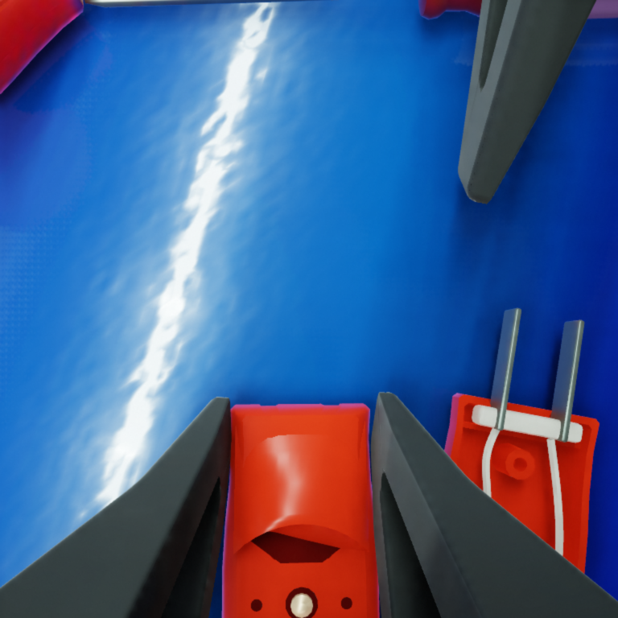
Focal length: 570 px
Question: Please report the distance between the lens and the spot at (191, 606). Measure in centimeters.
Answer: 9.1

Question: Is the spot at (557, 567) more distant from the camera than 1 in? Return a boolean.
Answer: True

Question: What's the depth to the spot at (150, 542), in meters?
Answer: 0.064

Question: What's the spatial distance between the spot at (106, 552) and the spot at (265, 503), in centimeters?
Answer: 4.8

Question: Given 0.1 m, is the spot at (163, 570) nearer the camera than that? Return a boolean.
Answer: True

